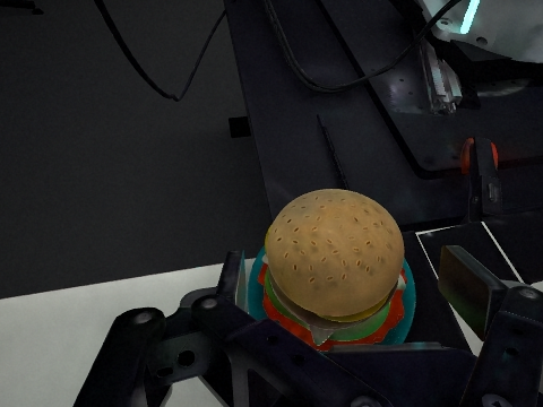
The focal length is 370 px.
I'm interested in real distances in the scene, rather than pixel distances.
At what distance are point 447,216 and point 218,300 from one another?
25.8 cm

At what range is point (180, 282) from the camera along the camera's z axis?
22.5cm

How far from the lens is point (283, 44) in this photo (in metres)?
0.458

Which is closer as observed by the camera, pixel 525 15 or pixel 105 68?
pixel 525 15

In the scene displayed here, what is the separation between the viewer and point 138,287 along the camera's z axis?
0.733 feet

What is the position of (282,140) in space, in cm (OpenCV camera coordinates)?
(1.1, -6.3, 36.8)

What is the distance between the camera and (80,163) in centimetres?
136.7

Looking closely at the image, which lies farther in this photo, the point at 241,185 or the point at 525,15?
the point at 241,185

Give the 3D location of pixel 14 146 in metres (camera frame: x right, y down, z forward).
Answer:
(-0.973, -0.217, 1.424)

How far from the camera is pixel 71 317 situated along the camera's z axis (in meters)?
0.212

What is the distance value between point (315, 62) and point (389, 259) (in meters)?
0.361

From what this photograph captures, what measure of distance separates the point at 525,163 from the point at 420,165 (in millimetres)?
108

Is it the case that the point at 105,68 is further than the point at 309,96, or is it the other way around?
the point at 105,68

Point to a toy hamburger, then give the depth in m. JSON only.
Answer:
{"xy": [358, 259], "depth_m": 0.155}

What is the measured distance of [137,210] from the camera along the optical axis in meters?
1.230

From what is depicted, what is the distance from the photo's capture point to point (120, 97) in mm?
1615

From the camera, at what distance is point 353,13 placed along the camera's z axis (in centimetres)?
51.6

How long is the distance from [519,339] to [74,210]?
1.347m
